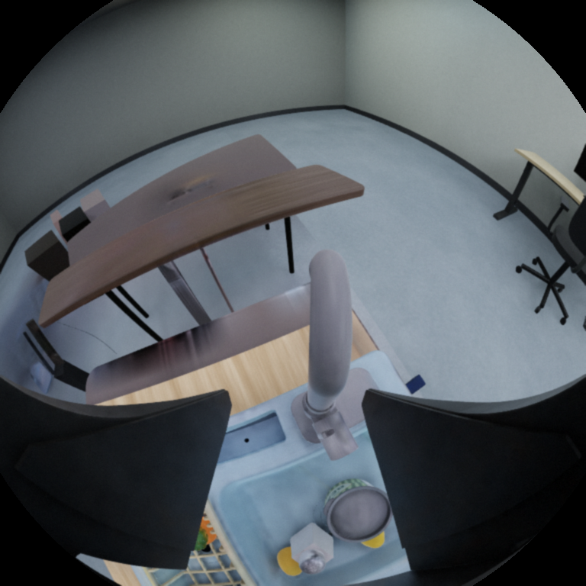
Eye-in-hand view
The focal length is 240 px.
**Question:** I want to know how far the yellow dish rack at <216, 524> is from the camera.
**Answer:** Approx. 0.140m

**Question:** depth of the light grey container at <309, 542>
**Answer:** Approx. 0.138m

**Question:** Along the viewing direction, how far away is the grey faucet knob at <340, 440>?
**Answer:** Approx. 0.155m

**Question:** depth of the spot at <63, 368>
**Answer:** Approx. 0.574m

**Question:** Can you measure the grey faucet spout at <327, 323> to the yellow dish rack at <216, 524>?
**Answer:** Approx. 0.232m

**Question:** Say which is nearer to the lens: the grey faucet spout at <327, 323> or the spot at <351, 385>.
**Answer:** The grey faucet spout at <327, 323>

